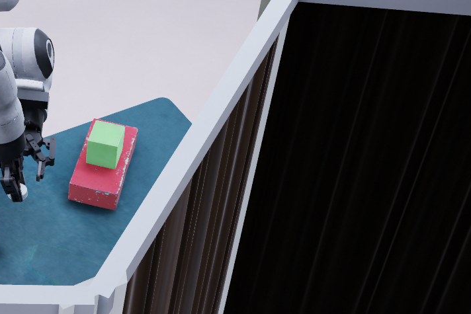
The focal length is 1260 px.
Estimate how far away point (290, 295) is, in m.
2.159
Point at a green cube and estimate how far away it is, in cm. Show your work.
Location: (110, 143)
Edge pixels: (100, 166), (109, 123)
Size in pixels = √((109 − 100)² + (166 − 123)²) = 44 px
True size ≈ 9.9 cm
Depth = focal length × true size ÷ size in pixels = 1260 × 9.9 ÷ 44 = 283.5 cm
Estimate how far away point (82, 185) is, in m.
2.773
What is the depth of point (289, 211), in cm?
200.3
